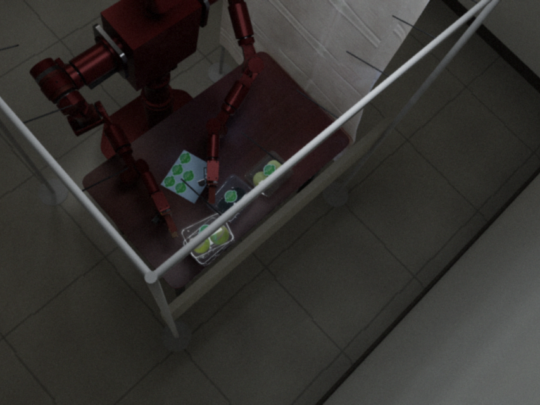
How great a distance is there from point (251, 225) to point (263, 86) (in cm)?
64.8

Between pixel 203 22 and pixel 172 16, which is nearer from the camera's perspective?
pixel 172 16

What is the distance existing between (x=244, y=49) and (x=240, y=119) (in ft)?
1.112

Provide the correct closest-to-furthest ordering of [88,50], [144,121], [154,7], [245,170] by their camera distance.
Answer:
1. [154,7]
2. [88,50]
3. [245,170]
4. [144,121]

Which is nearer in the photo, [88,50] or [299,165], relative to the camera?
[88,50]

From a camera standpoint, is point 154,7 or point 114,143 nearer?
point 154,7

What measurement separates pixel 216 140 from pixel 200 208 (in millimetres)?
312

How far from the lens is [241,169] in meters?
2.173

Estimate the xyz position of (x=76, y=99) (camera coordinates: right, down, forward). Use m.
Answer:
(-0.610, -0.324, 1.634)

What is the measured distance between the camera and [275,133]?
7.370ft

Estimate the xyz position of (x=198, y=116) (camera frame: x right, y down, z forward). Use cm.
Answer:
(-30.7, -36.8, 221.8)

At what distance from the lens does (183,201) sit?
2094mm

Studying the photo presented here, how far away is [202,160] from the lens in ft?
7.080

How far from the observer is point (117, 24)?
1.647m

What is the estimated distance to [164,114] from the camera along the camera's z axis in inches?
91.17

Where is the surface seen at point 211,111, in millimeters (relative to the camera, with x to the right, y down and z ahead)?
(-254, -395, 2235)

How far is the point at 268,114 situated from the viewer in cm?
227.1

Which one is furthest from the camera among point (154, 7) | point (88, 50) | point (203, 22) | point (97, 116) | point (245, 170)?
point (245, 170)

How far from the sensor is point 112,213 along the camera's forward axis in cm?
203.8

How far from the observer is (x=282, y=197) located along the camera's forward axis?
2161 millimetres

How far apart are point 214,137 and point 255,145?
1.031 feet

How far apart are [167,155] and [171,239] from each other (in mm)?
356

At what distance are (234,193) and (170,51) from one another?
1.918 ft
